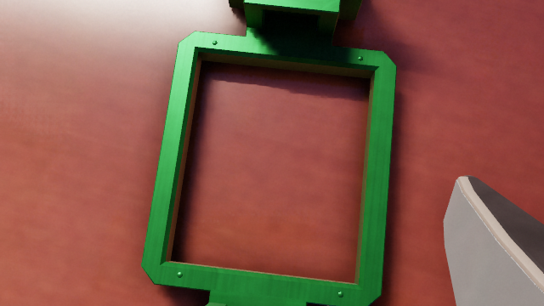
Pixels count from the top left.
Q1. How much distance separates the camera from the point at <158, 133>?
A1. 0.131 m

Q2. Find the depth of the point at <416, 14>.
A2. 0.138 m

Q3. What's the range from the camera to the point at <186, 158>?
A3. 0.130 m

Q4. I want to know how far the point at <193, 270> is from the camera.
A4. 0.116 m

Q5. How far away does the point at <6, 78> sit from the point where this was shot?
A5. 0.135 m

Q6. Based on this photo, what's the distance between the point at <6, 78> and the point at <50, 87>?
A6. 0.013 m

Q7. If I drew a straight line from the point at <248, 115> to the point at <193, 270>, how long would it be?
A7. 0.045 m

